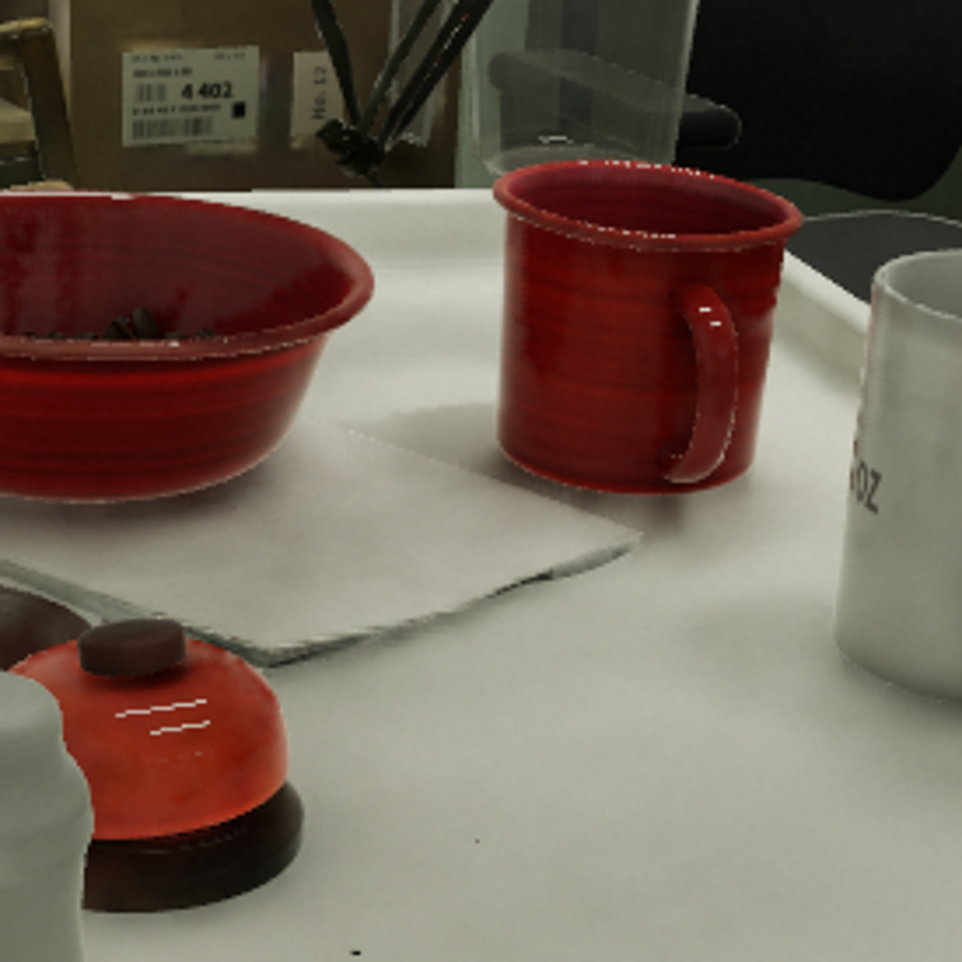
Prompt: Can you estimate how wide the red mug at (676,281) actually is? Measure in mm.
Response: My estimate is 80 mm.

Prompt: How far does the small grey shaker at (1,953) sit from the red mug at (676,281)? Measure in mm.
Response: Roughly 363 mm in a straight line.

